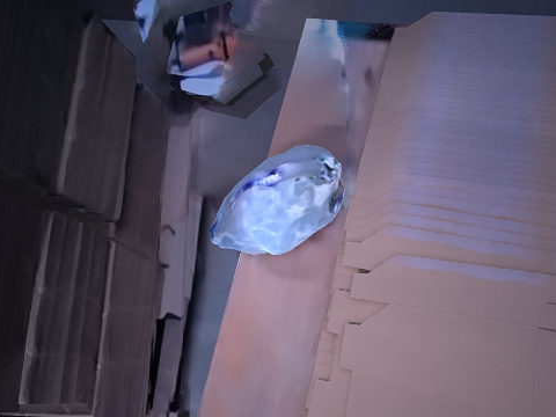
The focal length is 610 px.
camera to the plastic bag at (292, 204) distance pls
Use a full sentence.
The photo places the plastic bag at (292, 204) at a depth of 119.7 centimeters.

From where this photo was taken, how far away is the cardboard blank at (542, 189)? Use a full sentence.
The cardboard blank at (542, 189) lies at roughly 114.6 centimeters from the camera.

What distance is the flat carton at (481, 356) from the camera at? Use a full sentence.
The estimated depth of the flat carton at (481, 356) from the camera is 107.3 centimeters.

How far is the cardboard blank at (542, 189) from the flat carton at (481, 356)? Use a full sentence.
The real-world distance between the cardboard blank at (542, 189) and the flat carton at (481, 356) is approximately 33.1 centimeters.

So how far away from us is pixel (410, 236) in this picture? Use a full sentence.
The z-distance from the camera to pixel (410, 236) is 117.0 centimeters.

